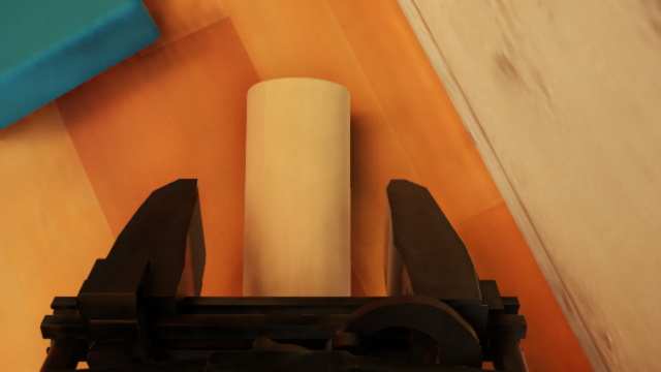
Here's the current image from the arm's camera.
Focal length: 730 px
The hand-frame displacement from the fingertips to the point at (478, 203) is 5 centimetres to the right, 1 centimetre down and 2 centimetres forward.
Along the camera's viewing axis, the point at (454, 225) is 22 centimetres out.
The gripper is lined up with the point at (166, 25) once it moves 4 centimetres to the left and 3 centimetres up.
